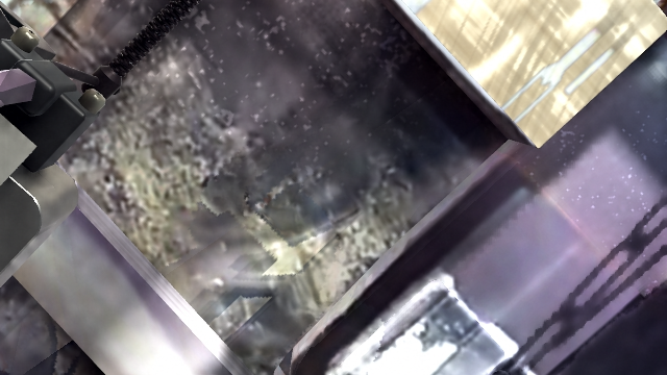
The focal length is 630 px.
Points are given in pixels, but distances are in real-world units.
1. How far are the spot at (464, 327) and the spot at (642, 280) from each other? A rough figure will do.
approx. 9 centimetres
2. If I'm looking through this camera, how far away is the spot at (611, 356)? A rough figure will do.
approx. 31 centimetres
3. Judging from the image, how far is the spot at (611, 356) from the spot at (458, 23)? A rough figure will do.
approx. 19 centimetres
4. Estimate the real-world distance between the spot at (22, 210) and the spot at (504, 304). A rough figure will do.
approx. 24 centimetres
5. The spot at (642, 280) is it farther from camera than the spot at (458, 23)? (yes/no)
yes
6. What is the depth value of the spot at (504, 304)? A rough figure will do.
approx. 31 centimetres
